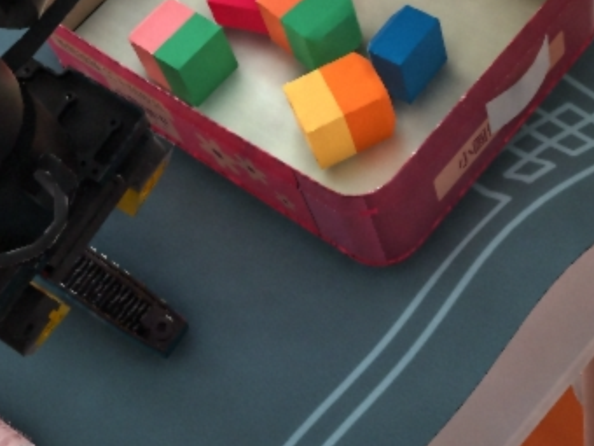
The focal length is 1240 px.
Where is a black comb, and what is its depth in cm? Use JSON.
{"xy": [154, 329], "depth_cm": 57.5}
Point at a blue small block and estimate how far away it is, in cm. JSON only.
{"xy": [407, 44], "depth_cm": 59.3}
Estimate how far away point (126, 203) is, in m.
0.555
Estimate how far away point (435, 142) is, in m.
0.536
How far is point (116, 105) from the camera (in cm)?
48.9
